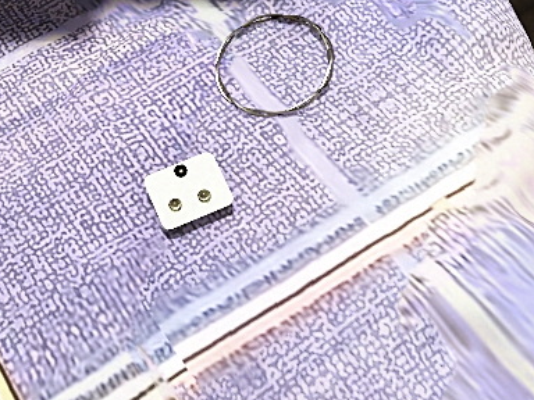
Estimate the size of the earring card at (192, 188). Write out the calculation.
True span ~ 3.0 cm
Endpoints: (153, 205), (222, 176)
Span in pixels = sqrt((222 - 153)**2 + (205 - 176)**2) = 75 px
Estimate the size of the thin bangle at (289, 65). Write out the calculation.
True span ~ 5.1 cm
Endpoints: (215, 65), (333, 65)
Span in pixels = 333 - 215 = 118 px
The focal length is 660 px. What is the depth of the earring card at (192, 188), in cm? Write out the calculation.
Distance = focal length * true span / span in pixels = 660 * 3.0 / 75 = 26.4 cm
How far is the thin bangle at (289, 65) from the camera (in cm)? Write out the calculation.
Distance = focal length * true span / span in pixels = 660 * 5.1 / 118 = 28.5 cm
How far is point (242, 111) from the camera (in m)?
0.28
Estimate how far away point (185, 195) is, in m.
0.26
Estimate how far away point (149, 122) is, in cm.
28.1
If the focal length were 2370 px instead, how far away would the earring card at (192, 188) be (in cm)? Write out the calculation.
Distance = focal length * true span / span in pixels = 2370 * 3.0 / 75 = 94.8 cm
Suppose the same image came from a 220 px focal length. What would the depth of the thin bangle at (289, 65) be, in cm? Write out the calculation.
Distance = focal length * true span / span in pixels = 220 * 5.1 / 118 = 9.5 cm
